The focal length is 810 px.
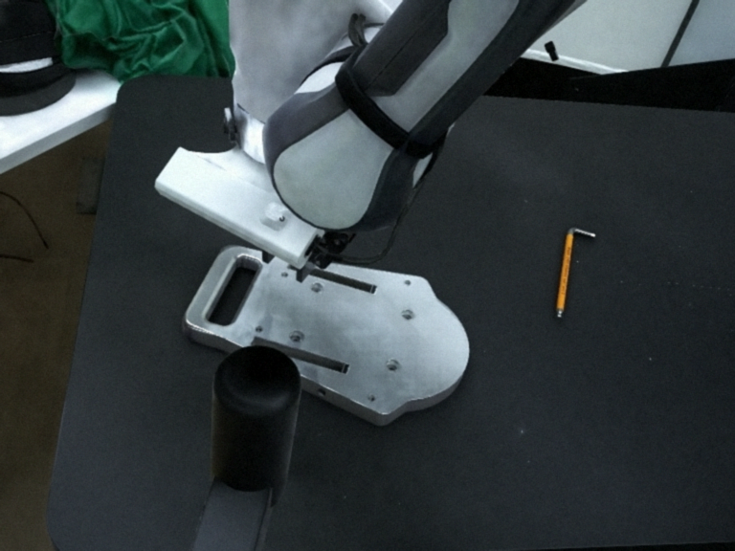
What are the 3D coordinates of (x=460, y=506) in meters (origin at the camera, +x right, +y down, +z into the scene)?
(0.084, 0.207, 0.728)

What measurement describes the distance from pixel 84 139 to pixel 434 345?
162.0 centimetres

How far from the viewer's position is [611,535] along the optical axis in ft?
2.401

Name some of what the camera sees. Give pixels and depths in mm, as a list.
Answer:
- silver metal plate [342, 348]: 804 mm

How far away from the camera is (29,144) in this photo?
1.007m

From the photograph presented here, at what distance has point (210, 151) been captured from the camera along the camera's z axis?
101.3cm

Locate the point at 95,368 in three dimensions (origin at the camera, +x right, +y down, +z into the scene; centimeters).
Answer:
(-25.8, 8.8, 76.9)

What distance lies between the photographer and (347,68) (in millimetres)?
429

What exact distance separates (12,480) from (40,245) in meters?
0.606

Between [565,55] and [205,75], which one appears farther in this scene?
[565,55]

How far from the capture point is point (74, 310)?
1.761 meters

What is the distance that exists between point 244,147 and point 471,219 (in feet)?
1.417

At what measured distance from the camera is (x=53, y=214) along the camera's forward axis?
6.388ft

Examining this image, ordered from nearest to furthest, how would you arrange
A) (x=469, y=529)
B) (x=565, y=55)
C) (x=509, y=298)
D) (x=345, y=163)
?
(x=345, y=163) < (x=469, y=529) < (x=509, y=298) < (x=565, y=55)

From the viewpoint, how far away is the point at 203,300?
0.819 metres

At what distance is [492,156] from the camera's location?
1097 millimetres

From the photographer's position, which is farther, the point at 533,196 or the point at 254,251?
the point at 533,196

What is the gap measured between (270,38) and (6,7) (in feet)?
2.266
